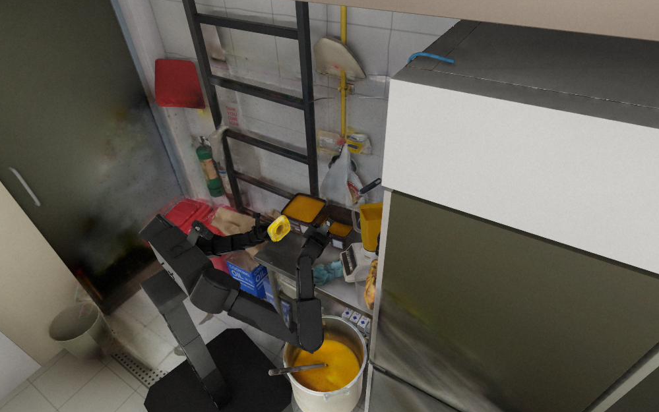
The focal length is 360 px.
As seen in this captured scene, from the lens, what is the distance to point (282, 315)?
2.143 metres

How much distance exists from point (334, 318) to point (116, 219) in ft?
5.604

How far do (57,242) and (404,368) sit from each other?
7.071ft

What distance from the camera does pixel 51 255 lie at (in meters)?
2.132

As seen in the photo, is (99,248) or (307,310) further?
(99,248)

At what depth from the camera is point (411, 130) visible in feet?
2.327

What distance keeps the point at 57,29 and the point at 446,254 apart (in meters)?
2.193

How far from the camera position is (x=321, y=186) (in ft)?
6.641

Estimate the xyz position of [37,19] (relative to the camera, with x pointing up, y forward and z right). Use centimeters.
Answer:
(91.0, 177.2, -142.4)

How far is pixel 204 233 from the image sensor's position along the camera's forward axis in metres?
1.285

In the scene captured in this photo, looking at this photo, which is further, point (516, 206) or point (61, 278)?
point (61, 278)

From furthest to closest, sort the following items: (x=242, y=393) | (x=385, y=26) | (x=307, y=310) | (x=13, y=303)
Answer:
(x=13, y=303)
(x=242, y=393)
(x=385, y=26)
(x=307, y=310)

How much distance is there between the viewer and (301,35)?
142.5cm

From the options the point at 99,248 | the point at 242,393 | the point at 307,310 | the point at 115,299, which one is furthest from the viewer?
the point at 115,299

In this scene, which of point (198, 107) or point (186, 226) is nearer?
point (198, 107)

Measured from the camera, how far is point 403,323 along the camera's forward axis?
43.62 inches

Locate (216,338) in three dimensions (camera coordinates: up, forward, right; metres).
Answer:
(-0.790, 2.145, -0.674)

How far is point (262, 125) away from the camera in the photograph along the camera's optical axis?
217.2 cm

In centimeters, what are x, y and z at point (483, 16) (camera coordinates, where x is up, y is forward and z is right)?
(13.3, 25.3, 10.8)

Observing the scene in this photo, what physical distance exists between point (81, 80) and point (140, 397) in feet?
6.091

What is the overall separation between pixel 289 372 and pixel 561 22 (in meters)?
1.629

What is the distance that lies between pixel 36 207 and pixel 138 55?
1065 millimetres

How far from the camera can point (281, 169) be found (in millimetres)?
2318
